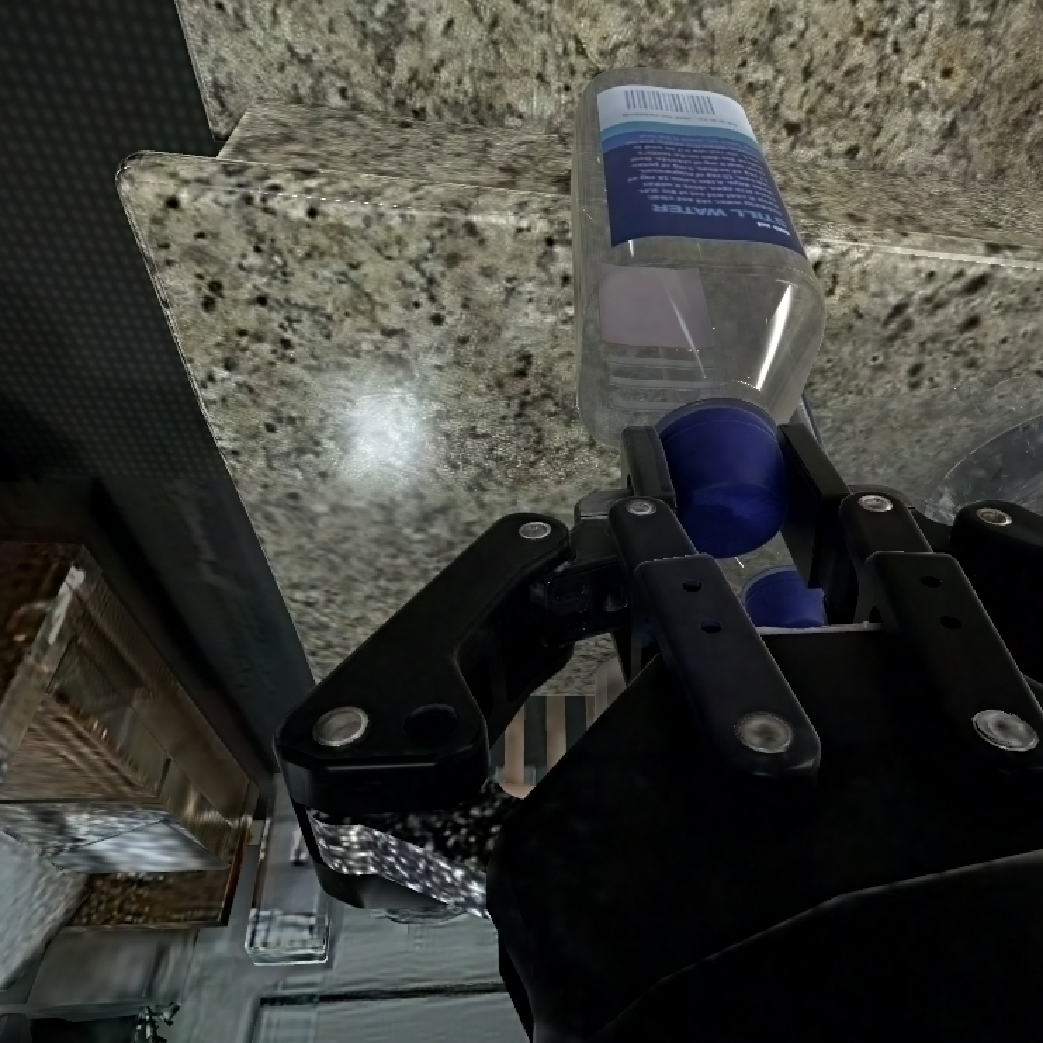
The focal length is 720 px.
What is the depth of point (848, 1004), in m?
0.04
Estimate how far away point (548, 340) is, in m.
0.38
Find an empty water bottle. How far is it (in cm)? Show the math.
Location: (661, 215)
Edges: (572, 260), (806, 253)
Span in the image = √((806 - 572)² + (260 - 253)²) = 234 px
Actual span ≈ 6.2 cm
Depth = focal length × actual span / span in the image = 720 × 6.2 / 234 = 19.1 cm
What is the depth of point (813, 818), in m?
0.07
